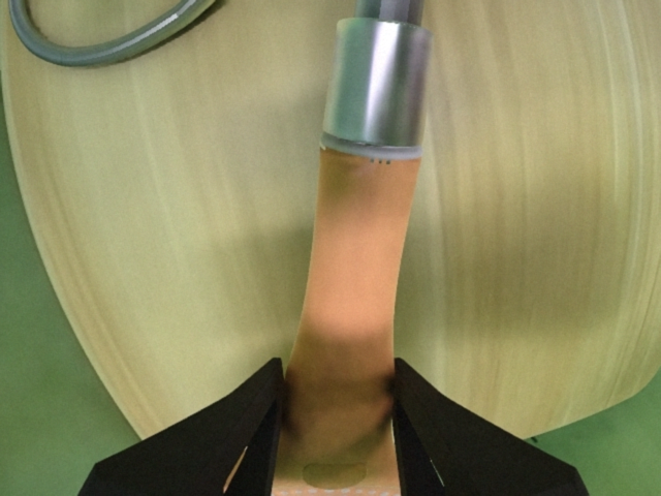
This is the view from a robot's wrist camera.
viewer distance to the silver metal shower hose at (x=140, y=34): 14.5 centimeters
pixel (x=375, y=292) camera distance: 8.2 centimeters
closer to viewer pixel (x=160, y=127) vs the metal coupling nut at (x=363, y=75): The metal coupling nut at (x=363, y=75)
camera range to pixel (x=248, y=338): 23.2 centimeters
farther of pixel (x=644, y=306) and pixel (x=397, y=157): Pixel (x=644, y=306)
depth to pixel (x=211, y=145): 18.4 centimeters
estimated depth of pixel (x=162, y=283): 22.0 centimeters
